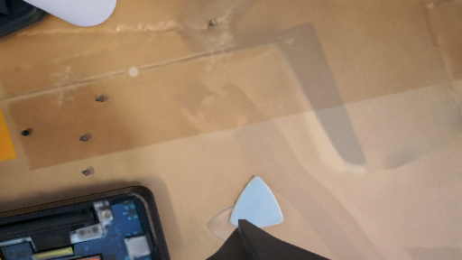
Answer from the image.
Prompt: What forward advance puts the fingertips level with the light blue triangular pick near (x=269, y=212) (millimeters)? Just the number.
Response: 68

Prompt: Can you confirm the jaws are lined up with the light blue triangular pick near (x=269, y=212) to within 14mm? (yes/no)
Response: No

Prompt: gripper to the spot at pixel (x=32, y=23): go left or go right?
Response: left

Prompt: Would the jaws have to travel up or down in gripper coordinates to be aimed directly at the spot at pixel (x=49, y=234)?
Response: down

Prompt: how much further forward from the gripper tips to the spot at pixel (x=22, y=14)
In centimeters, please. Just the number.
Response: 6.1

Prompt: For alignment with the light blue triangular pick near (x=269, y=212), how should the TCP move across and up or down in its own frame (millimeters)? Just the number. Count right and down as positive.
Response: (23, 24)

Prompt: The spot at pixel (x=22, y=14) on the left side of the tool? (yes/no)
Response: Yes

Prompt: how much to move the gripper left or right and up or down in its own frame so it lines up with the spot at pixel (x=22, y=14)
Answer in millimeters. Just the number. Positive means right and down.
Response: (-126, -101)

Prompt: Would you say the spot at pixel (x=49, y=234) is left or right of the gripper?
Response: left

